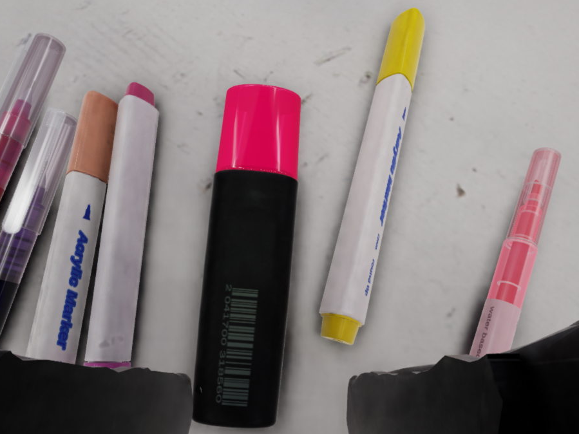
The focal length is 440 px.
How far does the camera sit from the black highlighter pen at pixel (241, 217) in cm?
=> 13
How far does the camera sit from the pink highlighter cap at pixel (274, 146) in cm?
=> 14
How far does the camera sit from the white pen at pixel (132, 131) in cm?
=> 15
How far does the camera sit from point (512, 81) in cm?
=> 17
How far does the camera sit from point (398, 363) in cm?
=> 14
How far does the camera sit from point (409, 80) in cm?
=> 16
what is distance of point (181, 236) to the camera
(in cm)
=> 15
